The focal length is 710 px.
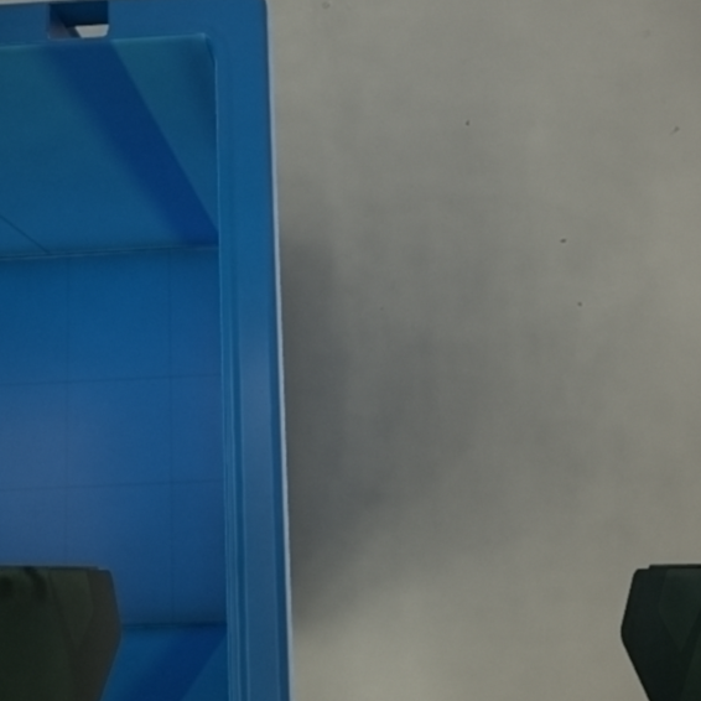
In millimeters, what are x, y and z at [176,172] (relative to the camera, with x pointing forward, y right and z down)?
(183, -45, -46)

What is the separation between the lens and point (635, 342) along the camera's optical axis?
0.814 ft

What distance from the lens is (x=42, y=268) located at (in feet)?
0.774

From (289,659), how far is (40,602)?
0.057m

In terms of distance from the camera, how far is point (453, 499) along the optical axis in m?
0.241

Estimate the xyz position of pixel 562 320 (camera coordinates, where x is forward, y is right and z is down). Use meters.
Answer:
(0.251, 0.075, -0.011)

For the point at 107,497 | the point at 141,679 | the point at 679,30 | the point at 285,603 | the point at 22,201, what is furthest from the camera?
the point at 679,30

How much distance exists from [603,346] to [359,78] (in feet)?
0.443

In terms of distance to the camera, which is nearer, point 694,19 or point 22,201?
point 22,201

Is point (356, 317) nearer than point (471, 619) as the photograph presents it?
No

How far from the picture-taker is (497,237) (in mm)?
258

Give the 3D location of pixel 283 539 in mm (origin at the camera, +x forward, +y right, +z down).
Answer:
(116, -11, 31)

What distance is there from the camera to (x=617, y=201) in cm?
25.8

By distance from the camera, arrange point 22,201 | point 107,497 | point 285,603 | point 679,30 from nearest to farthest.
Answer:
point 285,603 < point 22,201 < point 107,497 < point 679,30

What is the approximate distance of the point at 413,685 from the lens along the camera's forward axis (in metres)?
0.230

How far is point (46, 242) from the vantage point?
226 mm

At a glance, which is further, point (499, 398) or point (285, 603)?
point (499, 398)

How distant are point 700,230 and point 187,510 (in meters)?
0.201

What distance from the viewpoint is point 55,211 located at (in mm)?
203

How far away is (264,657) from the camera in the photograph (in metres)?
0.113

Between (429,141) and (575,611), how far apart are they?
6.79 inches

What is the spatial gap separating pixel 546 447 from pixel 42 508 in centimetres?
16.7

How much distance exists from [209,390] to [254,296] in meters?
0.113
